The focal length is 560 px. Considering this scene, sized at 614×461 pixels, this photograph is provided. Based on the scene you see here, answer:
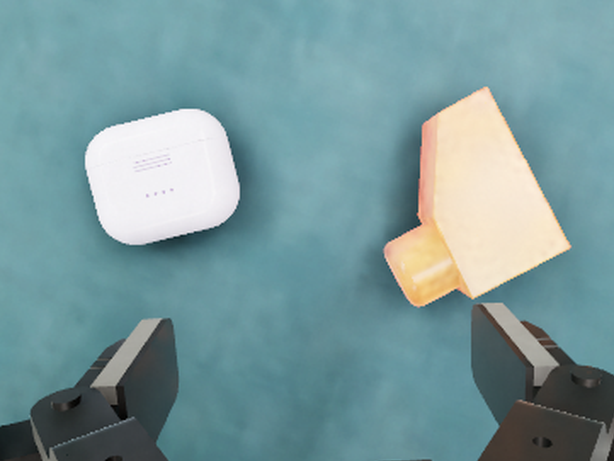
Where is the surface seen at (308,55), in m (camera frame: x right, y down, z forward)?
(0.001, -0.070, 0.219)

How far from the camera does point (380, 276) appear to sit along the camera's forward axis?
0.224 meters

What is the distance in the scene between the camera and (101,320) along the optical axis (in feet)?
0.751

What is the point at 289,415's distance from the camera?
9.00 inches

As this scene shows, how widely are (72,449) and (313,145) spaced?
15.9cm

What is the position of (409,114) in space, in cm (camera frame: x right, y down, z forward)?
(4.1, -4.6, 21.9)

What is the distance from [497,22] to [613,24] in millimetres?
45

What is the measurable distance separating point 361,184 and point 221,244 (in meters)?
0.061

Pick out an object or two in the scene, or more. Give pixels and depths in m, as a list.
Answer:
- orange angular block (466, 187): 0.190 m
- white earbud case (162, 152): 0.201 m

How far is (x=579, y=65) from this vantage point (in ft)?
0.708

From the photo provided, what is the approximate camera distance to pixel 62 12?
0.222 m

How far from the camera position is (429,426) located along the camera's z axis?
0.744ft

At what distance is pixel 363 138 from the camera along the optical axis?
0.724 feet

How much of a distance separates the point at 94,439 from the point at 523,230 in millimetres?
153

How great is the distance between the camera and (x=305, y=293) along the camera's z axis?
0.225m
